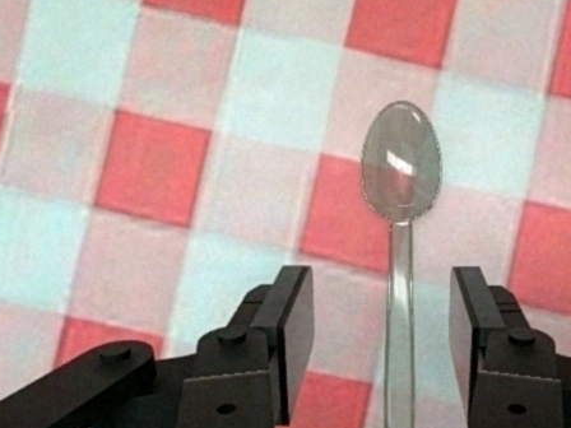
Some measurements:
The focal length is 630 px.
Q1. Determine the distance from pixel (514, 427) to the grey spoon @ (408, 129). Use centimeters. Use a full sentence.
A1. Measured in 3D, the distance from pixel (514, 427) to the grey spoon @ (408, 129) is 17.1 cm.

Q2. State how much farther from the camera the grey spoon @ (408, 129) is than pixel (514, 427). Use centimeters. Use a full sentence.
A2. Seen from the camera, the grey spoon @ (408, 129) lies further off than pixel (514, 427) by about 15.9 cm.

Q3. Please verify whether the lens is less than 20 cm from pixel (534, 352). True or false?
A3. True

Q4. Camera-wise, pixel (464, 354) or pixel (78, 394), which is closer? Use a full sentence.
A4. Of pixel (464, 354) and pixel (78, 394), the shallower in depth is pixel (78, 394).

